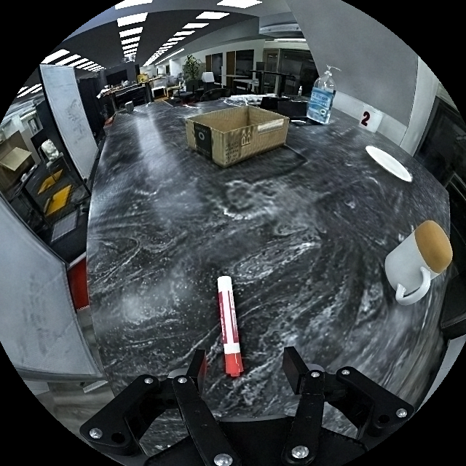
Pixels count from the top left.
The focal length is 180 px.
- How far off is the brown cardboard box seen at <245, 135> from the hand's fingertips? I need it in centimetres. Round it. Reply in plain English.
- Straight-line range from the fingertips to the brown cardboard box seen at <245, 135>: 38cm.
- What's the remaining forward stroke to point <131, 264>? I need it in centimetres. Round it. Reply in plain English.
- To be level with point <131, 264>, the gripper must still advance 11cm.
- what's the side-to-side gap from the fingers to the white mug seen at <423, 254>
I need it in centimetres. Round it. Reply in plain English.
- Seen from the wrist camera, the white mug seen at <423, 254> is offset from the fingertips by 26cm to the right.
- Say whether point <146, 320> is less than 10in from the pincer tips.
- Yes.
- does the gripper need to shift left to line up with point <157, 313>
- Yes.
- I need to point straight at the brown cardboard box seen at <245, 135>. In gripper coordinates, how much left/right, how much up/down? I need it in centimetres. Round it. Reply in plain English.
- The in-plane displacement from the gripper axis to the brown cardboard box seen at <245, 135> amounts to 2cm to the right and 33cm up.
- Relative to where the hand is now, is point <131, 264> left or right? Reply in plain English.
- In the photo, point <131, 264> is found to the left of the gripper.
